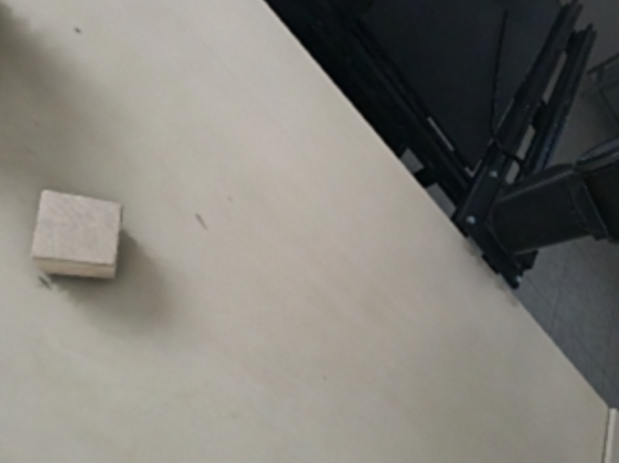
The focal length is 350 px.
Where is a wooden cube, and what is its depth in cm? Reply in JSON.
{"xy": [95, 226], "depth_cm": 19.9}
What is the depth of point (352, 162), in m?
0.368
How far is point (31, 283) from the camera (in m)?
0.212
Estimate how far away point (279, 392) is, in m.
0.280
